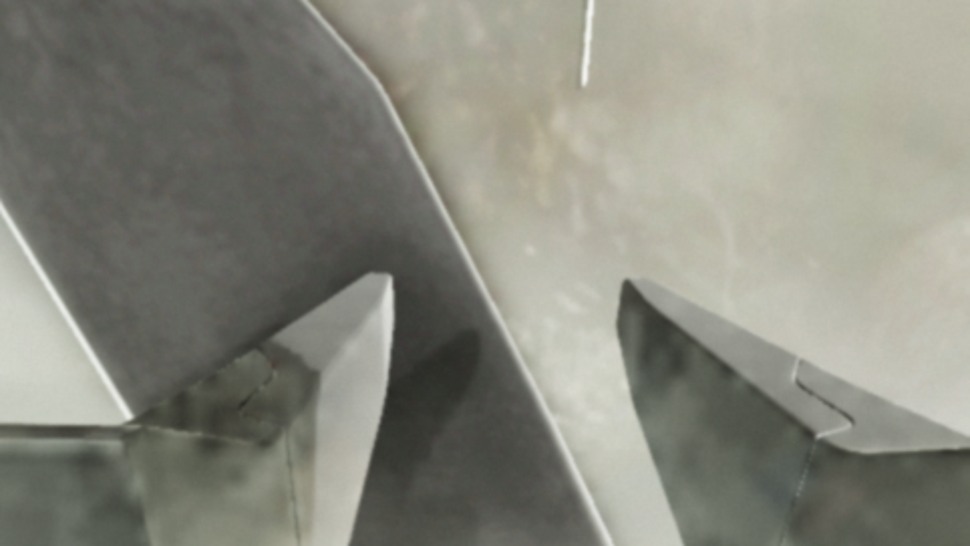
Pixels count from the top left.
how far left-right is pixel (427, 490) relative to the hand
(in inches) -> left by 0.6 in
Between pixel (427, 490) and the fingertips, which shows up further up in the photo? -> the fingertips
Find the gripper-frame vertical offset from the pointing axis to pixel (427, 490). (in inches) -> down by 2.8 in
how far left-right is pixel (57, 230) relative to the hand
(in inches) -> left by 3.7 in
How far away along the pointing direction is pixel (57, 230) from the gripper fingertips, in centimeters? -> ~2.5 cm
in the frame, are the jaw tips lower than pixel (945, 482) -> no
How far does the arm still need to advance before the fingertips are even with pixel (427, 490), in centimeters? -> ~2.7 cm
